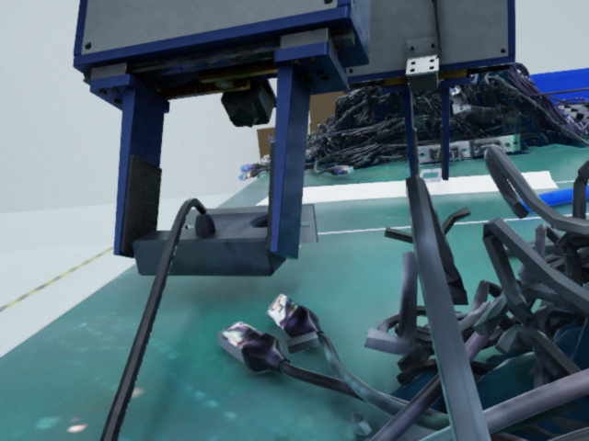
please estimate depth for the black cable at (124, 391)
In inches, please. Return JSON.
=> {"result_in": 4.8}
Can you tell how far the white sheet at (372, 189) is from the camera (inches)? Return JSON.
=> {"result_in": 20.5}
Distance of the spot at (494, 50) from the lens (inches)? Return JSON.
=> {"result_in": 17.0}
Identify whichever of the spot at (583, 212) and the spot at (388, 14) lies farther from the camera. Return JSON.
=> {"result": "spot at (388, 14)"}
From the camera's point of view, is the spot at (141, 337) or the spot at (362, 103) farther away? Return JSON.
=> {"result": "spot at (362, 103)"}
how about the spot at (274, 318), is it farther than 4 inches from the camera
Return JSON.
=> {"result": true}
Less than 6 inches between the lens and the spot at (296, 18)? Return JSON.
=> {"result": false}
